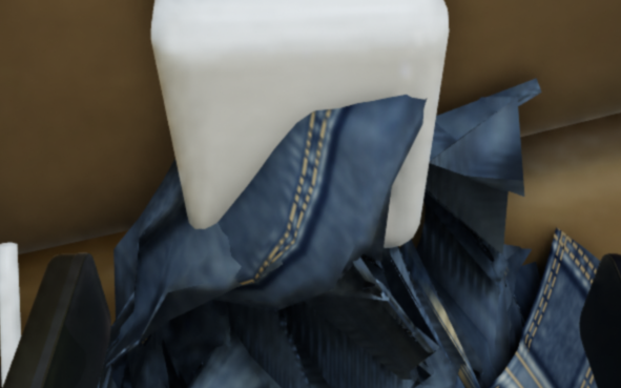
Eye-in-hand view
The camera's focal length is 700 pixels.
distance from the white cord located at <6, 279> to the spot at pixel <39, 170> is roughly two inches
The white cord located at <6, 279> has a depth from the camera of six inches.
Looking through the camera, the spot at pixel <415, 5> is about five inches away.
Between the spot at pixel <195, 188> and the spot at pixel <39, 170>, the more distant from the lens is the spot at pixel <39, 170>.
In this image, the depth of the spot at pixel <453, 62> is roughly seven inches.
